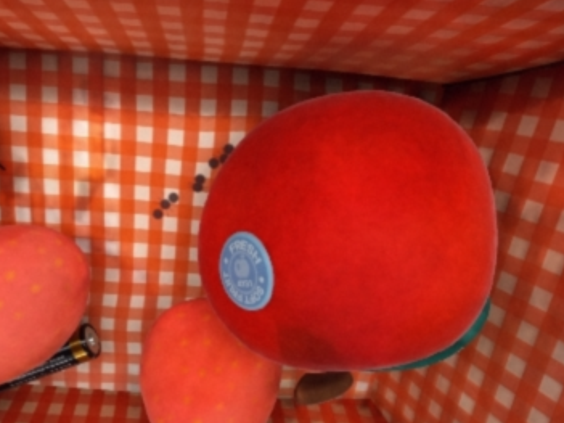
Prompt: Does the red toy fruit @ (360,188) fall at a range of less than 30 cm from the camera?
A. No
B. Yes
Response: B.

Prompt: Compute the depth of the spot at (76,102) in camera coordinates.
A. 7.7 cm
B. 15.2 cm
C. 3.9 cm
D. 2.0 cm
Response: B.

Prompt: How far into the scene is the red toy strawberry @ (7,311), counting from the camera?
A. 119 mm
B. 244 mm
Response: A.

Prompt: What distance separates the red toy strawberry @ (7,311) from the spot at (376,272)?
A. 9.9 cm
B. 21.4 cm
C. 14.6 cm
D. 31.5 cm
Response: A.

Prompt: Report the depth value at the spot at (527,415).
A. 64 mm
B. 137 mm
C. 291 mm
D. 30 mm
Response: B.

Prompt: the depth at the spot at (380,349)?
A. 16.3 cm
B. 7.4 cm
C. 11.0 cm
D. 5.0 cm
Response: C.

